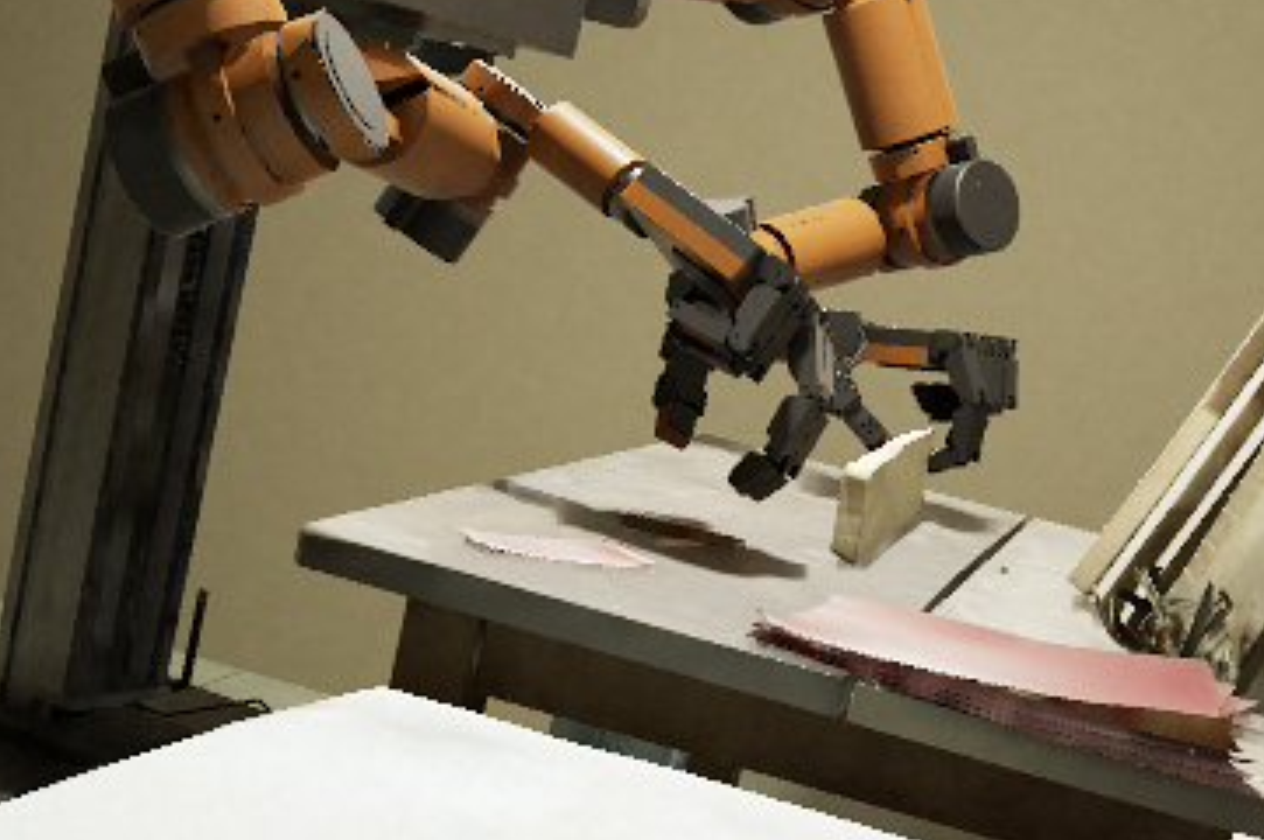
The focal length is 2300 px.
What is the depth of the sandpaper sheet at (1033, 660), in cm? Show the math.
Actual span ≈ 26.1 cm
Opposite edges: (819, 607), (1218, 706)
Span in the image = √((1218 - 819)² + (706 - 607)²) = 411 px
Distance from the camera = focal length × actual span / span in the image = 2300 × 26.1 / 411 = 146.1 cm
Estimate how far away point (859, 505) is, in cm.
175.1
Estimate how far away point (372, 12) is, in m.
1.960
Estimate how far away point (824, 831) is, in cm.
127.0
